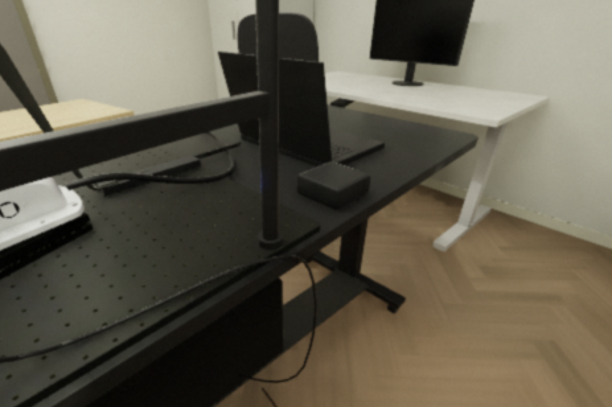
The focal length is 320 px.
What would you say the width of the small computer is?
Approximately 13.4 cm.
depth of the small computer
Approximately 60.8 cm.
